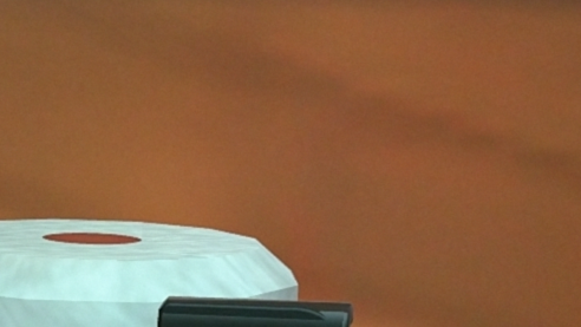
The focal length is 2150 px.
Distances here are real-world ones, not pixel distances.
How far is point (575, 26) away from point (397, 155)?
Answer: 87 mm
What is the distance between the camera and point (18, 290)?
Answer: 354 mm
Point (148, 250) vs point (575, 26): is the first one nearer the camera?
Answer: yes
What is the distance between the camera and point (195, 118)?
Answer: 802 mm
Say the depth of point (531, 184).
Answer: 835 mm
i need the depth for point (397, 155)
Answer: 821 mm
how far is it point (18, 290) to point (228, 121)
Answer: 453 mm
Point (228, 121) — depth?
Answer: 805 mm
